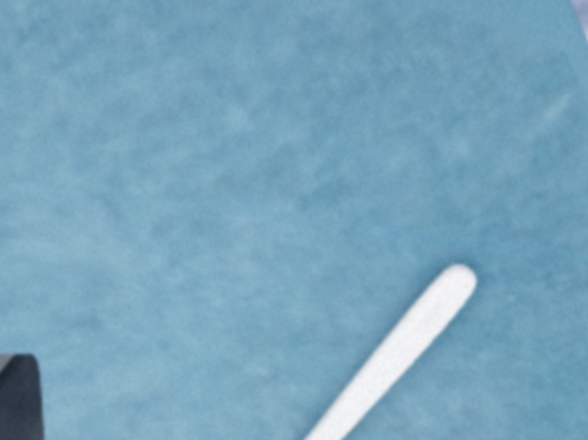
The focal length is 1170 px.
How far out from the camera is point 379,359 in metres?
0.465

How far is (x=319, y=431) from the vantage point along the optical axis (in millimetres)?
476

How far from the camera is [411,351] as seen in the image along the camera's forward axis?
46.3 centimetres

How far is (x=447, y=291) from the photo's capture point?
1.493ft
